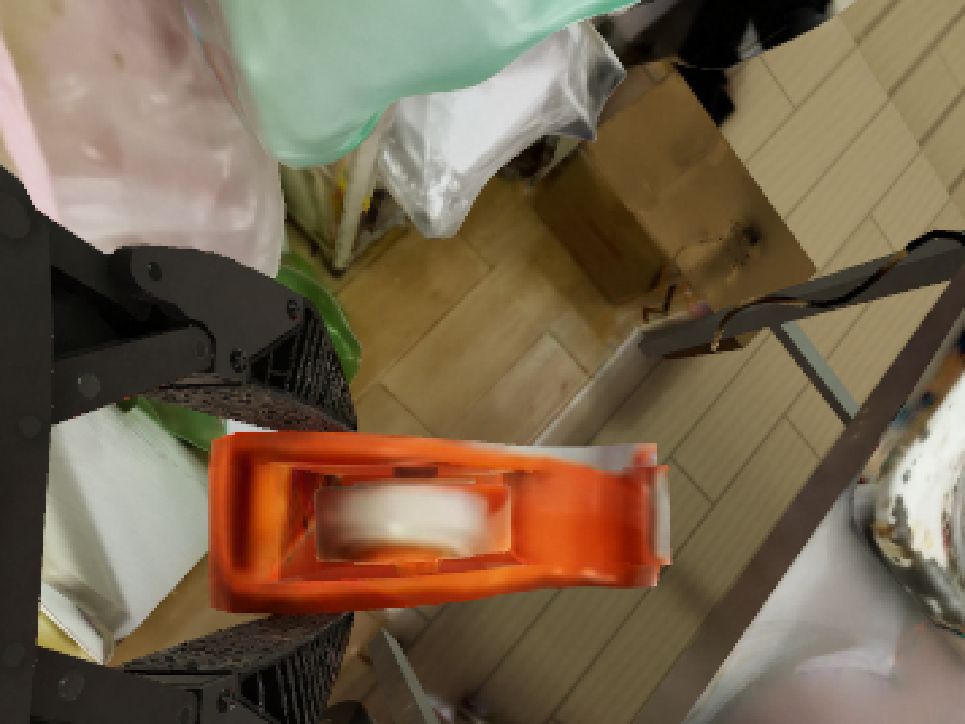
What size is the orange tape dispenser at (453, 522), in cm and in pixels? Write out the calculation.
Actual span ≈ 13.0 cm
Edges: (208, 522), (669, 522)
Apparent span = 669 - 208 = 461 px
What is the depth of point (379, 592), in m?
0.171
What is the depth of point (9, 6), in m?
0.375
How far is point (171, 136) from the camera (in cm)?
43.7
